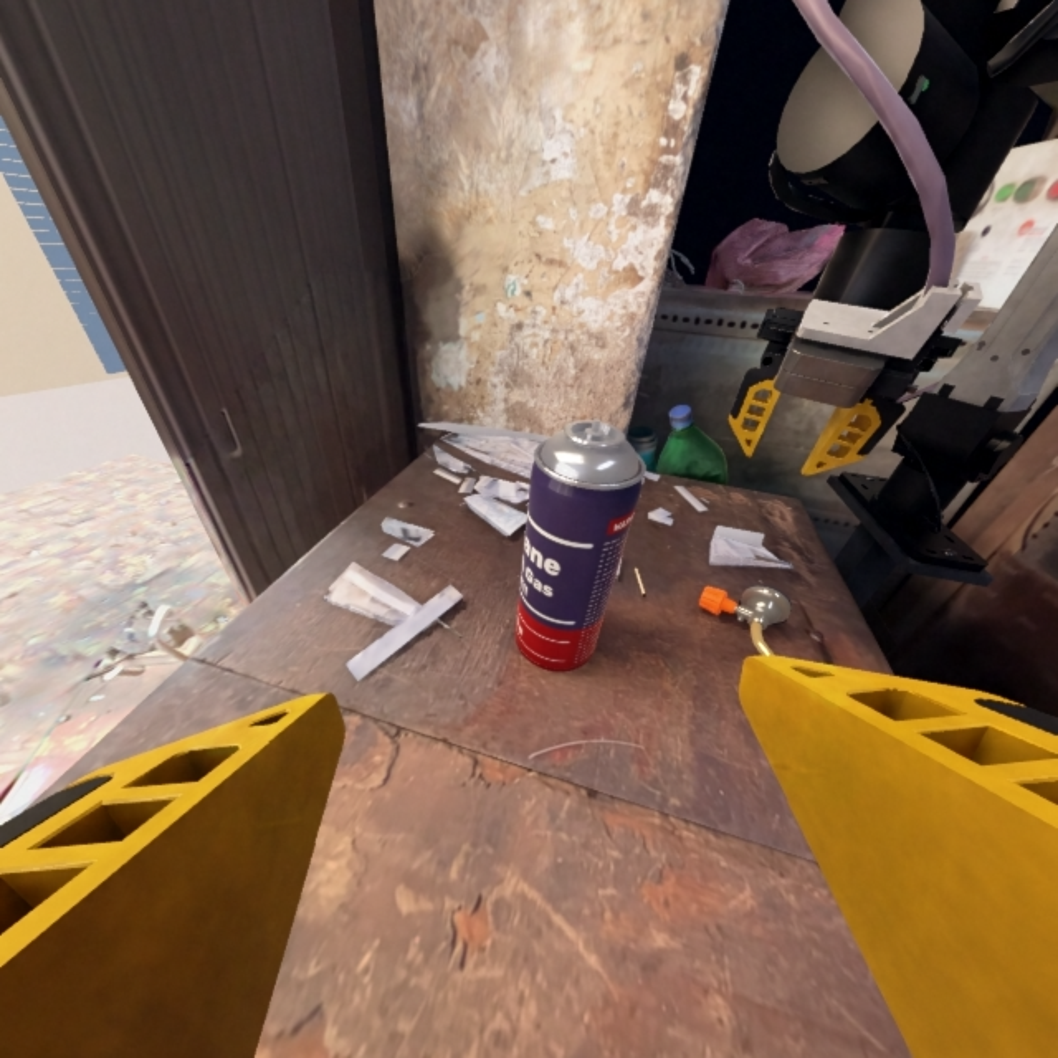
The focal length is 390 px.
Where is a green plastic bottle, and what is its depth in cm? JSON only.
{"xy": [685, 460], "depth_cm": 55.9}
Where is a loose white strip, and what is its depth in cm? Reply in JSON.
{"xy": [367, 662], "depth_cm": 28.1}
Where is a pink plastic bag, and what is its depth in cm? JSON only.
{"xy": [769, 265], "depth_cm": 66.2}
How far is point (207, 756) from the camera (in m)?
0.069
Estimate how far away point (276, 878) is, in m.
0.069
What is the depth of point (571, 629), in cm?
26.2
